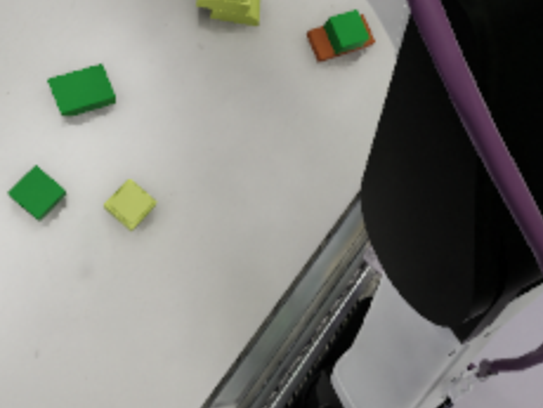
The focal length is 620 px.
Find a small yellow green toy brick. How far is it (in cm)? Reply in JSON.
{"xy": [131, 208], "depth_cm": 51.5}
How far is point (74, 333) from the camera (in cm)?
50.7
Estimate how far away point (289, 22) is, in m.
0.614
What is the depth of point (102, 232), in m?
0.528
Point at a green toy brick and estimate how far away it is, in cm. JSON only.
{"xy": [76, 86], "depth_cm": 52.1}
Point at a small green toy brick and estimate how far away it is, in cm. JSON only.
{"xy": [38, 189], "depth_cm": 49.8}
